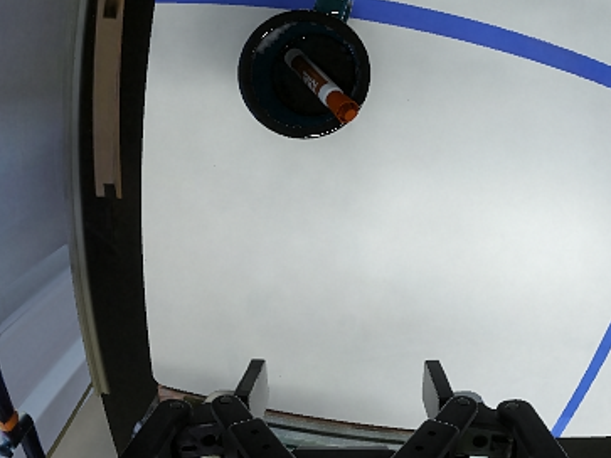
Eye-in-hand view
Q: Is the marker at <298, 59> farther from the camera than the spot at pixel <355, 160>, or is it the other way around?
A: The spot at pixel <355, 160>
Q: please estimate depth for the spot at pixel <297, 260>
A: 475 mm
Q: Depth reading at the spot at pixel <236, 226>?
A: 470 mm
Q: Estimate the distance from the camera to the spot at pixel <261, 157>.
A: 439 mm
